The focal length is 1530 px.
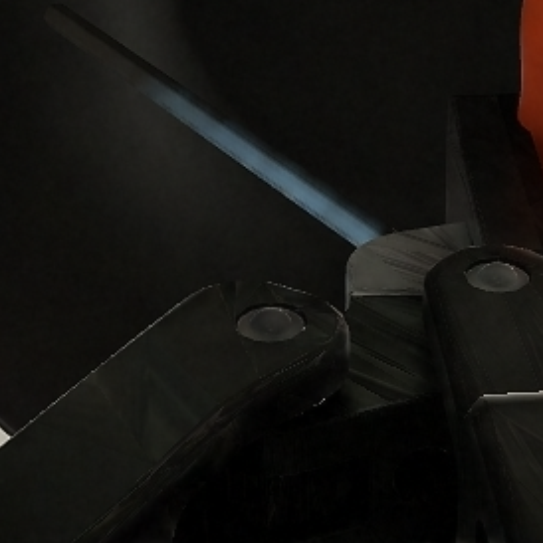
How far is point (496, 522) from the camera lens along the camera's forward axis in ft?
0.296

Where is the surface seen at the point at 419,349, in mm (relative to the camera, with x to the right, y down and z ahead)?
(12, 6, 122)

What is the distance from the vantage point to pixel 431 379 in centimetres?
11.8

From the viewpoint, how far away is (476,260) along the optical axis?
12.3 cm

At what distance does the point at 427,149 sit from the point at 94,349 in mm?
73

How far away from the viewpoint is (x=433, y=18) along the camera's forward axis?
0.271 m

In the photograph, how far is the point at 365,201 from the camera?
0.295 meters

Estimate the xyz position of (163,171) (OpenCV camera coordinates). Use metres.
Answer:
(-0.021, -0.020, 0.304)

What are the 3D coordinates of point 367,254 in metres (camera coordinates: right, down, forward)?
(0.009, -0.001, 0.135)

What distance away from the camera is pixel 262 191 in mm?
302

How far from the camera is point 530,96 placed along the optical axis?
149 millimetres

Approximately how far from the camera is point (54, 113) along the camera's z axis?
298mm

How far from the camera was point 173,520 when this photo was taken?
10.2 cm
